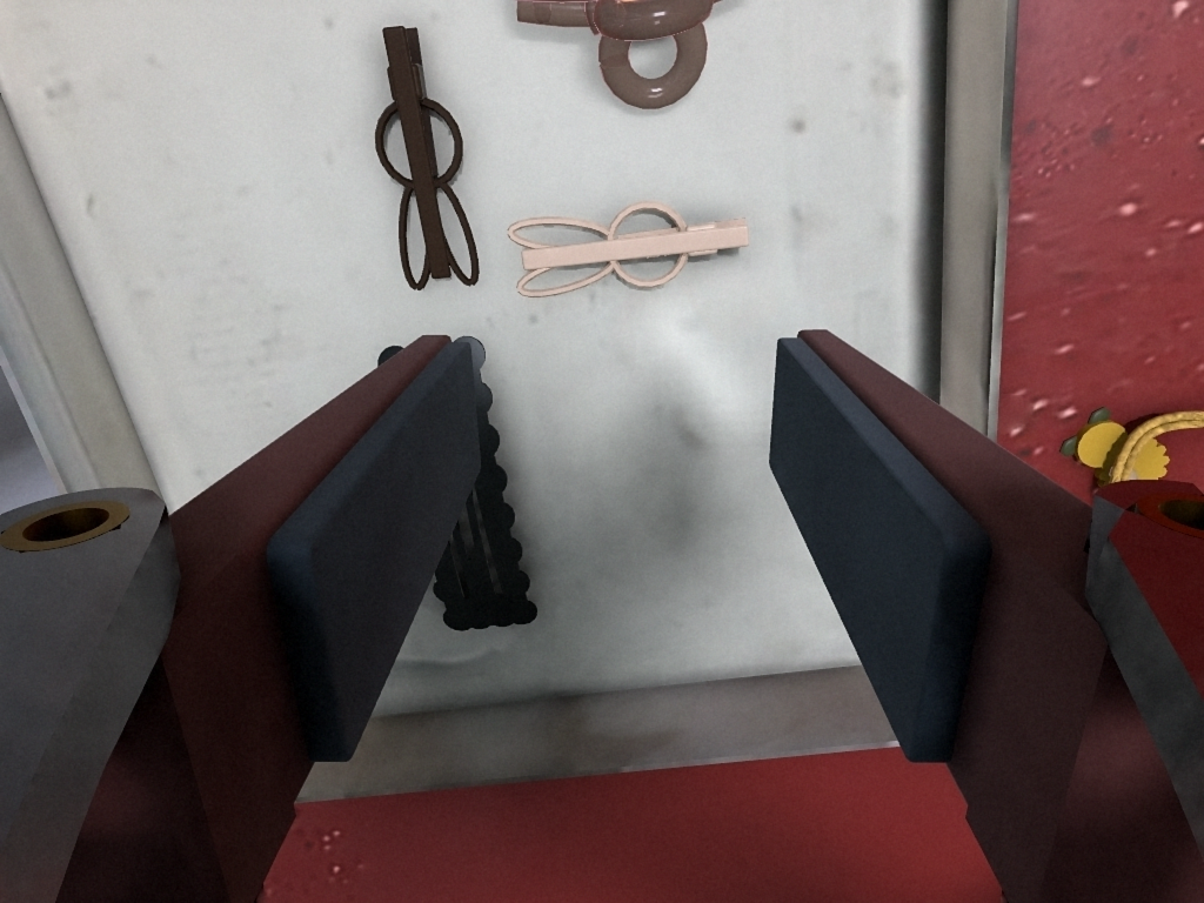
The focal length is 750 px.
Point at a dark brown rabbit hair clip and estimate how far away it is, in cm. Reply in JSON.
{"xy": [403, 80], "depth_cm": 16.0}
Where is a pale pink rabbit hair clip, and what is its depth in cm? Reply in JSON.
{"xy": [651, 247], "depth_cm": 17.3}
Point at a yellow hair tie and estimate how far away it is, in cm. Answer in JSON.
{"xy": [1099, 437], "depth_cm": 19.4}
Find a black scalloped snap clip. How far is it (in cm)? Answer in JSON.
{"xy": [480, 606], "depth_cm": 21.5}
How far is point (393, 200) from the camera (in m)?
0.18
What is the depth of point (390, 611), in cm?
6.9
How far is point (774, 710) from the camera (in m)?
0.21
